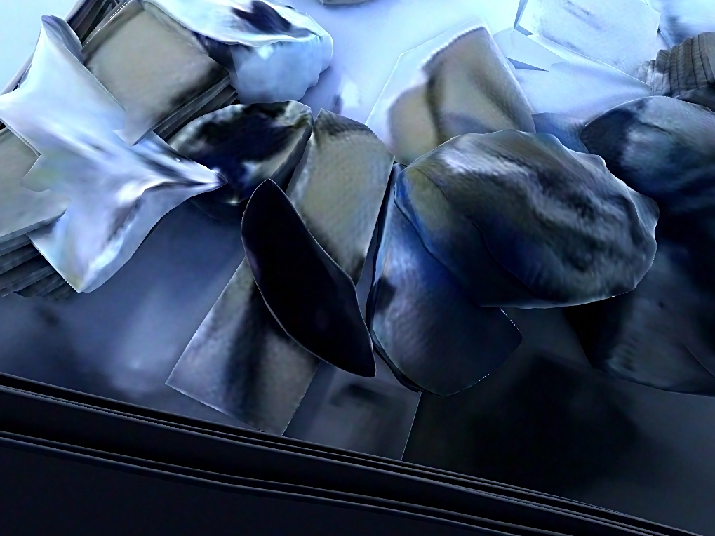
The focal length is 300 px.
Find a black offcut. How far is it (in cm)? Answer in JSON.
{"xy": [323, 296], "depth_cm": 18.0}
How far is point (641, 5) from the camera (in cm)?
43.4
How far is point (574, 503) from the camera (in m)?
0.111
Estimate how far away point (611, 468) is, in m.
0.303
